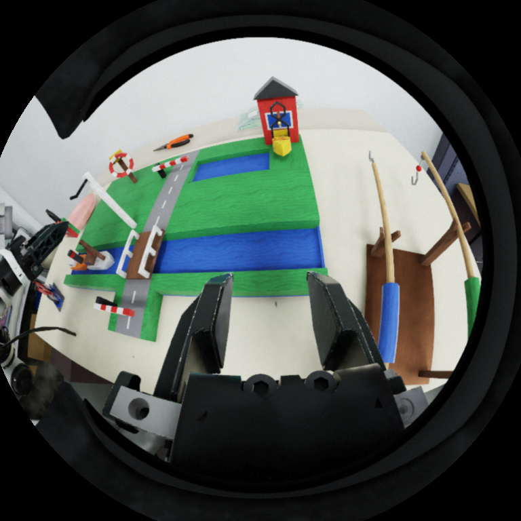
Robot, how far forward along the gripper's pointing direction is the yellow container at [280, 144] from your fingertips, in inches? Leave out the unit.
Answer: 9.7
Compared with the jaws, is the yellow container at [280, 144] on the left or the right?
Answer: right
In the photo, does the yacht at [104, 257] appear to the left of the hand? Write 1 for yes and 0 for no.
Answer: 1
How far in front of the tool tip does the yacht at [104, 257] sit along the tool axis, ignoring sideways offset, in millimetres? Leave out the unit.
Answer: 175
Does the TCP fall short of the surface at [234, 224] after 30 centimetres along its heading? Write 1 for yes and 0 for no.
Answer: 0
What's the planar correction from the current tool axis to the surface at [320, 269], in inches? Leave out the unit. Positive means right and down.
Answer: 2.6, 2.2
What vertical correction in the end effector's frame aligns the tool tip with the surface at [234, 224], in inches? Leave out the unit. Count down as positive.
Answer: 1.1
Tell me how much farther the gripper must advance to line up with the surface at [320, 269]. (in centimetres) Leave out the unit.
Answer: 9.4
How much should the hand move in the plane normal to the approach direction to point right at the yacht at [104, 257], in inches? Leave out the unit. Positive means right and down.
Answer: -12.7, 3.3
